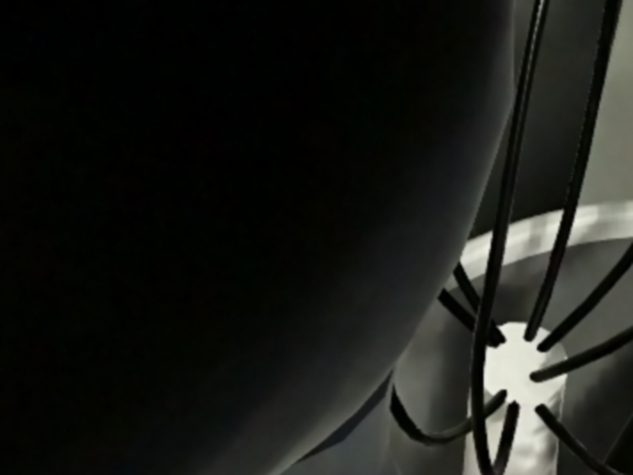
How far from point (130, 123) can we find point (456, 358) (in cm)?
17.5

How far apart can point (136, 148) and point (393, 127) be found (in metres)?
0.029

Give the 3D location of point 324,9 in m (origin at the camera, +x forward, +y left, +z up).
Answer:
(0.230, -0.001, 0.019)

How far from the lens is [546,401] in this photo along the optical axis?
1.143 ft

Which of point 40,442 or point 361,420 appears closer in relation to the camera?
point 40,442

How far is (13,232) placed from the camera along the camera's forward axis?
0.699 feet

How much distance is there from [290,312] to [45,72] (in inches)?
1.31

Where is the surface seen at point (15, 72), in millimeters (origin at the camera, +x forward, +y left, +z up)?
(212, 23, 13)

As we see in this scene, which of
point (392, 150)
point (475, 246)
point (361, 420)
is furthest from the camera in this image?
point (475, 246)

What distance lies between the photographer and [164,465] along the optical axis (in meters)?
0.234

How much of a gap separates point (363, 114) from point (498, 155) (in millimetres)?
336

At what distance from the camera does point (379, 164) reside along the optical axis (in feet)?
0.778

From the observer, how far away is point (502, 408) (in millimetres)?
349

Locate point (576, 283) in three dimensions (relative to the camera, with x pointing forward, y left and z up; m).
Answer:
(0.379, -0.035, -0.006)

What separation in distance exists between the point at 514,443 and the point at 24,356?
0.146 meters

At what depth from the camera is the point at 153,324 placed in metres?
0.223

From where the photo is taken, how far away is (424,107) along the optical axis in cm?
24.1

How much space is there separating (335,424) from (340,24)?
0.046 metres

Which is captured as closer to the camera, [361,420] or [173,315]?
[173,315]

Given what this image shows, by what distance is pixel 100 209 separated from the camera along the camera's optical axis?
0.216 m

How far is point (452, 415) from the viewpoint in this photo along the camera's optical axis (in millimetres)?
405

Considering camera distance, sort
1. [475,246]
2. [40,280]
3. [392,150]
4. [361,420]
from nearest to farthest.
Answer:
[40,280]
[392,150]
[361,420]
[475,246]

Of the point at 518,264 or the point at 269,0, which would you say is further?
the point at 518,264
